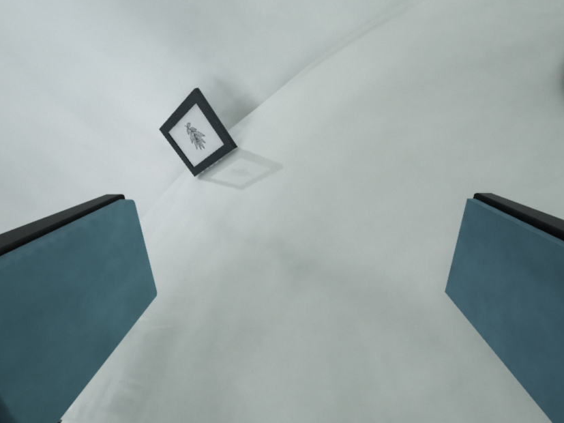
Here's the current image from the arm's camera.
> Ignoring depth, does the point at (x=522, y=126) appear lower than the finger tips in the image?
No
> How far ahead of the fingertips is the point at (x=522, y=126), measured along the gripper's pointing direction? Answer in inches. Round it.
Around 3 in
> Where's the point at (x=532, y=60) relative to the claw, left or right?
Right
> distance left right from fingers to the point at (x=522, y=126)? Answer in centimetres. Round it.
12 cm right
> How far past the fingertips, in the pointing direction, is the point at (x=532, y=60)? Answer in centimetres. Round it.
Around 12 cm
